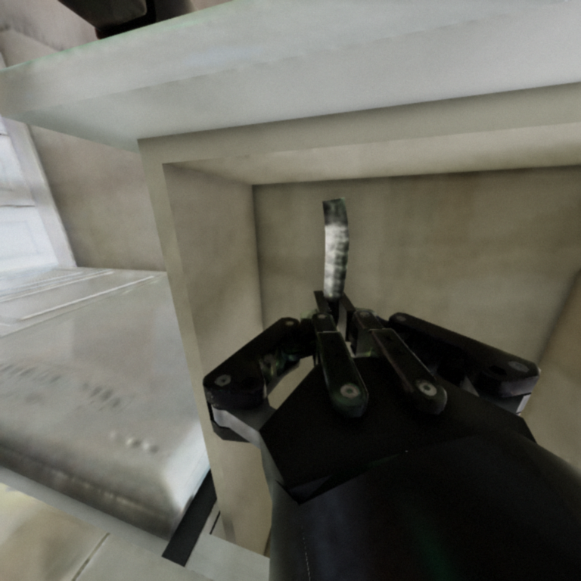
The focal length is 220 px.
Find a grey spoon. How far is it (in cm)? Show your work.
Location: (333, 238)
Opposite edges: (335, 199), (337, 322)
Apparent size = √((337 − 335)² + (322 − 199)²) = 123 px
Real size ≈ 8.2 cm
Depth = focal length × real size / apparent size = 220 × 8.2 / 123 = 14.7 cm
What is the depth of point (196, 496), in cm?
21.8
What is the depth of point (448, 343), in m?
0.101
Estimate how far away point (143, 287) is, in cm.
76.2
